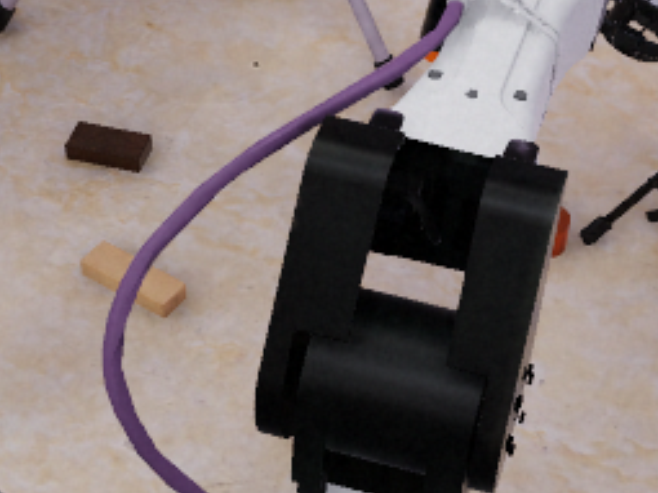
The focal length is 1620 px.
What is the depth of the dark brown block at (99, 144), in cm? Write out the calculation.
True size ≈ 6.3 cm
Opposite edges: (69, 138), (149, 154)
Size in pixels = √((149 − 69)² + (154 − 138)²) = 82 px
Distance = focal length × true size / size in pixels = 1620 × 6.3 / 82 = 124.5 cm
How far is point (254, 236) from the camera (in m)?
1.22
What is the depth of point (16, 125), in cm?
129.2
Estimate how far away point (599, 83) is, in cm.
137.7
